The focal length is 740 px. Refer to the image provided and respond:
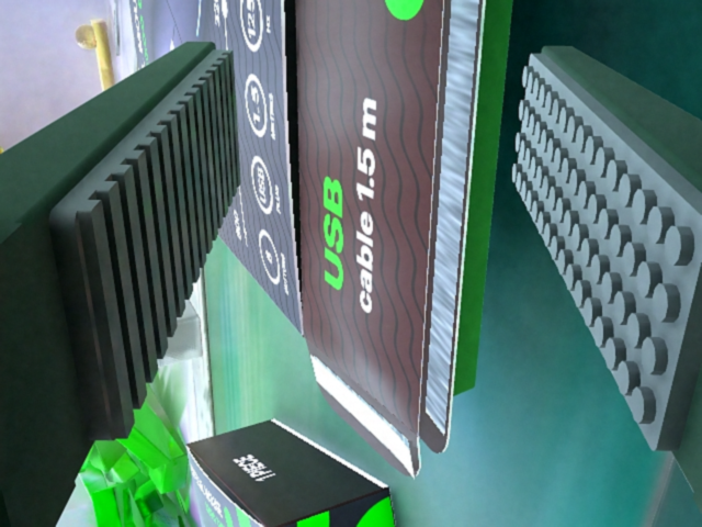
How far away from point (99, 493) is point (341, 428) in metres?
0.438

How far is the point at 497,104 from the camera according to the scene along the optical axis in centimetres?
15.6

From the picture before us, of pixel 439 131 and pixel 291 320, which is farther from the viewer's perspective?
pixel 291 320

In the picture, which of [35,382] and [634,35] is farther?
[634,35]

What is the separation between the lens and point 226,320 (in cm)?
52.4

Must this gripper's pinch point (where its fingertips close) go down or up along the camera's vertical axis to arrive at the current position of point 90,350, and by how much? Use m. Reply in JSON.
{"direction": "down", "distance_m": 0.030}

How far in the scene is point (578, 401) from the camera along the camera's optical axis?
0.196 m

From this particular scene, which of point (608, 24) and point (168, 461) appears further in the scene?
point (168, 461)

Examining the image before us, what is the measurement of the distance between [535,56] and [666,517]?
11.7 cm

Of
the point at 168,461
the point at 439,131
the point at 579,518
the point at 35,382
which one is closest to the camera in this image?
the point at 35,382

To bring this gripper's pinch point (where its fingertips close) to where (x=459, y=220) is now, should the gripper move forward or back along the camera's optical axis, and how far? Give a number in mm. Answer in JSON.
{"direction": "forward", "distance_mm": 19}

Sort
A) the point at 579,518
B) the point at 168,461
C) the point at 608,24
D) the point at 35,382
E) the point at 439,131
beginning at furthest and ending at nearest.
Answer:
the point at 168,461 > the point at 579,518 > the point at 608,24 > the point at 439,131 > the point at 35,382

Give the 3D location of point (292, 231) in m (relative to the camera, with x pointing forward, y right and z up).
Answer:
(0.199, -0.016, 0.009)

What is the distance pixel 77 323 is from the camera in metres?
0.059

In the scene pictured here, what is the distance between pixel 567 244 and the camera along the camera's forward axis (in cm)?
9.2

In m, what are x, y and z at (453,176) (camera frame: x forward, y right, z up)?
(0.138, 0.019, 0.016)

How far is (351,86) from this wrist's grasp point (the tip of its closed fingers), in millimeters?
45

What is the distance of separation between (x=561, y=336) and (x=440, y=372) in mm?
55

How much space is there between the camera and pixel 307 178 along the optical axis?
7.47 inches

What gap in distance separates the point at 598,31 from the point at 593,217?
10.4 centimetres

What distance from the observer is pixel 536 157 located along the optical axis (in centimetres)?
10.6

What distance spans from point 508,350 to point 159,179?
16.4 cm

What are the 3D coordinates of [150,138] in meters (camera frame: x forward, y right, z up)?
(0.072, -0.019, 0.012)

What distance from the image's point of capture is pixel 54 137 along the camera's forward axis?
6.9cm

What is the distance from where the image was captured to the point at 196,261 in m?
0.092

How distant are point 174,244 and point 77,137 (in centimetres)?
1.6

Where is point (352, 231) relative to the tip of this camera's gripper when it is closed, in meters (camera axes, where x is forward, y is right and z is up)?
(0.056, -0.004, -0.015)
